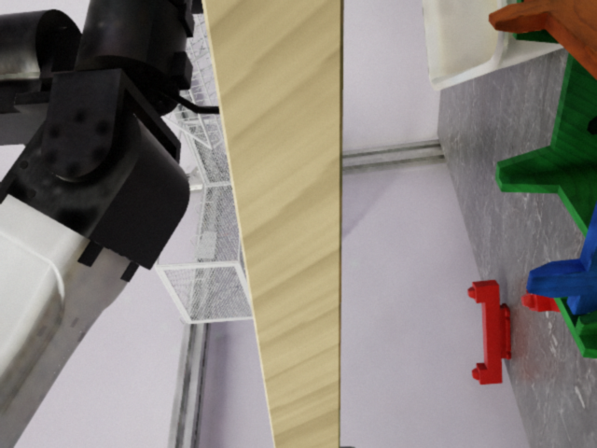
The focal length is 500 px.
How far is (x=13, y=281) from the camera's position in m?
0.23

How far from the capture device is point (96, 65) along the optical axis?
0.26 metres

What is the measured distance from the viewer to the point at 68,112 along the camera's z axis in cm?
23.7

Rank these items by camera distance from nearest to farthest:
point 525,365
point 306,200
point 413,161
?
point 306,200
point 525,365
point 413,161

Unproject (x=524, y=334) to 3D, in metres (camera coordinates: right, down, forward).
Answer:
(0.214, 0.104, 0.474)

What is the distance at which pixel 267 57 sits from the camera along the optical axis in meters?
0.03

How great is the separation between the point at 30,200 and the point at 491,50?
0.37 metres

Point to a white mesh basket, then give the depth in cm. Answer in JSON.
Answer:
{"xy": [184, 313], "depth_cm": 66.3}

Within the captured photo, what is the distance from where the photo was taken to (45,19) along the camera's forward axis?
0.28 metres

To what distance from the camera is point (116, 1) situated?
0.27 m

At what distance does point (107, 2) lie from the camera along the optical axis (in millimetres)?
270

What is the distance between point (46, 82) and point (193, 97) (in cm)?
29.3

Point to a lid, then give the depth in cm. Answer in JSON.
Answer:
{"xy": [286, 261], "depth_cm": 3.6}

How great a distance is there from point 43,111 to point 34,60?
0.03 m

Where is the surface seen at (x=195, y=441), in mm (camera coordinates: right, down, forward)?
(-125, 262, 607)

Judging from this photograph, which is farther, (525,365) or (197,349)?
(197,349)

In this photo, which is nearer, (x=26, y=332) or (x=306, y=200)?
(x=306, y=200)

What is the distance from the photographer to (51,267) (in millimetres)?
223

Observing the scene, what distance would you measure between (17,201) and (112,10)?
0.368 ft
